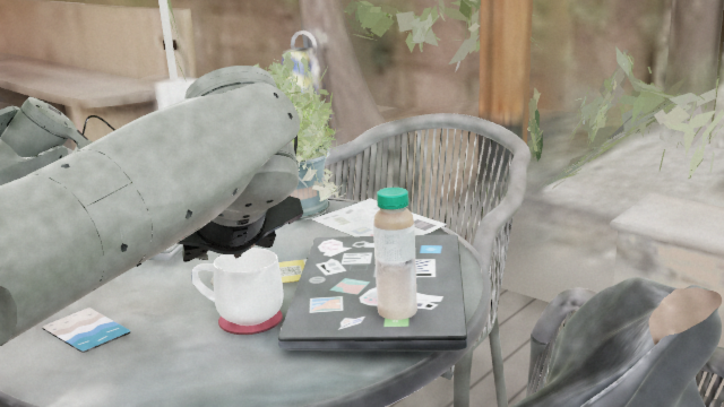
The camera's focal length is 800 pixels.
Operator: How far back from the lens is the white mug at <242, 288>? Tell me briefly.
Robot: The depth is 42 inches.
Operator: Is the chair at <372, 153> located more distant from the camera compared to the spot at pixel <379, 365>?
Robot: yes
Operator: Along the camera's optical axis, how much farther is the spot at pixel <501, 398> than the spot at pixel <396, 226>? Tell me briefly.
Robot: Close to 37 inches.
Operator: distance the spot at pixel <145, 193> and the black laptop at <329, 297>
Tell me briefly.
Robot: Around 26 inches.
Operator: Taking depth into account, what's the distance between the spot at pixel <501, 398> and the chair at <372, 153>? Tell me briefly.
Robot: Best guess: 27 inches.
